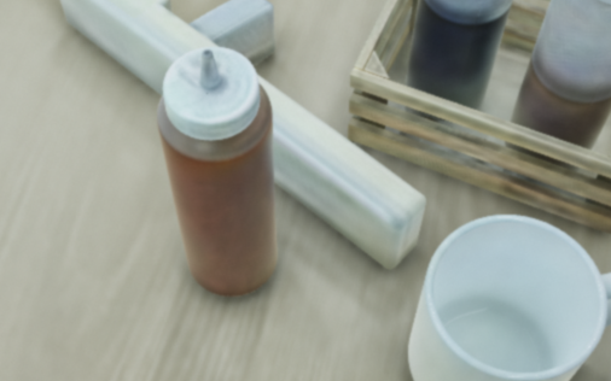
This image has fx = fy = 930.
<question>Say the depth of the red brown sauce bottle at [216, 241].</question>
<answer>Close to 438 millimeters.</answer>
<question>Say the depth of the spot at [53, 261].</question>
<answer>Close to 504 millimeters.</answer>
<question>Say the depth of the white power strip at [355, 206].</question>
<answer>Close to 477 millimeters.</answer>
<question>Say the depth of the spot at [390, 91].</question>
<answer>Close to 491 millimeters.</answer>
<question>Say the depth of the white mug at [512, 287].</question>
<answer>Close to 466 millimeters.</answer>
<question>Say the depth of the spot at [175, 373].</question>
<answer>Close to 472 millimeters.</answer>
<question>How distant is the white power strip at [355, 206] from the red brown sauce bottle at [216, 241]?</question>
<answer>79 millimeters</answer>
